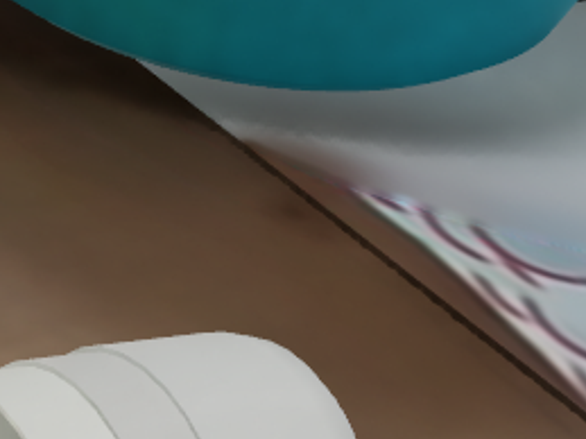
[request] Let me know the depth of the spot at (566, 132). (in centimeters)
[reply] The spot at (566, 132) sits 27.6 cm from the camera.
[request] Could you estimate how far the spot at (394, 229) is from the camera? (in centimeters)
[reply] Measured from the camera, the spot at (394, 229) is 22.2 cm away.
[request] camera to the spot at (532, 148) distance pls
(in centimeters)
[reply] From the look of it, the spot at (532, 148) is 26.5 cm from the camera.
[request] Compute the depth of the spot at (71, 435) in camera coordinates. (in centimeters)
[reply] The picture puts the spot at (71, 435) at a depth of 10.3 cm.
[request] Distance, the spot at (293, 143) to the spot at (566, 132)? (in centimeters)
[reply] Between the spot at (293, 143) and the spot at (566, 132), the distance is 8.4 cm.
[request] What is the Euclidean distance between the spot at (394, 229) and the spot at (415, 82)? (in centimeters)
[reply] From the spot at (394, 229) to the spot at (415, 82) it is 5.7 cm.
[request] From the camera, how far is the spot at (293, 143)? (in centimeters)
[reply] The camera is separated from the spot at (293, 143) by 24.5 cm.
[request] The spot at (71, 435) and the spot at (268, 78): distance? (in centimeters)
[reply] The 3D distance between the spot at (71, 435) and the spot at (268, 78) comes to 15.9 cm.
